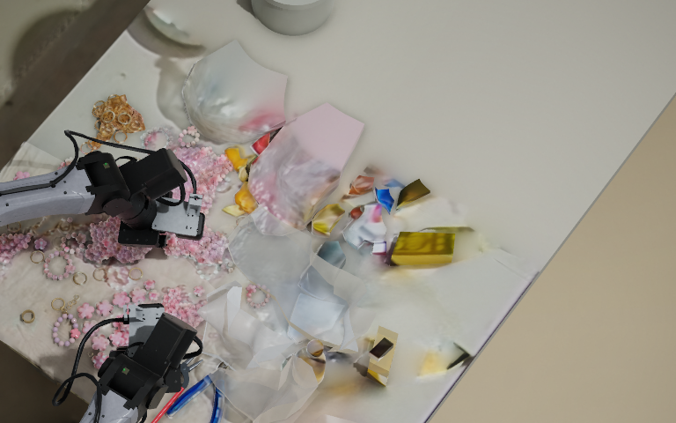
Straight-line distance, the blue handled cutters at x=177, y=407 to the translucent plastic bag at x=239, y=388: 0.3 feet.
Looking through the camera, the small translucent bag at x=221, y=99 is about 11.8 feet away.
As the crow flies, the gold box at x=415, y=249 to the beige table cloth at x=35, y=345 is 2.0 feet.
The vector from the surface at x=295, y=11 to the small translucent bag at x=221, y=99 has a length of 0.6 feet.
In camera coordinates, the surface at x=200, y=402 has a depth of 11.2 feet.
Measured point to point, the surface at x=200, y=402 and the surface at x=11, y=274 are 1.2 feet apart.
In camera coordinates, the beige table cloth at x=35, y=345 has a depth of 11.3 feet.
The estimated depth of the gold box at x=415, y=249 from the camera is 11.6 feet.
